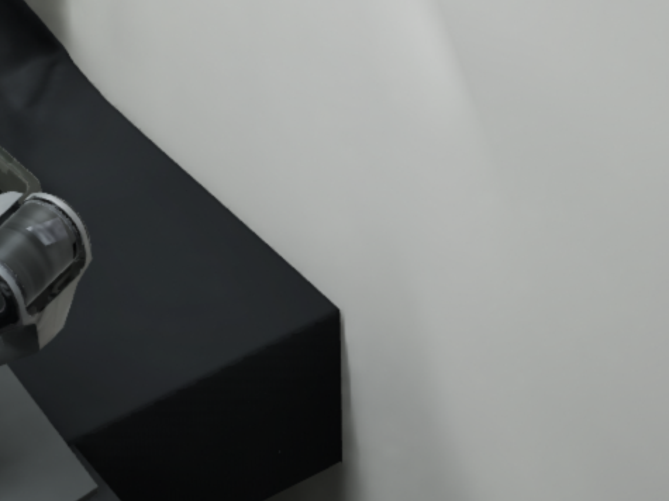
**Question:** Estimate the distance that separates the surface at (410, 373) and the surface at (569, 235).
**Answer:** ~0.38 m

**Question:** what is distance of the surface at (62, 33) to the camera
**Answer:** ~4.60 m

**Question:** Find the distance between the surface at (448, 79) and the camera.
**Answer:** ~4.05 m

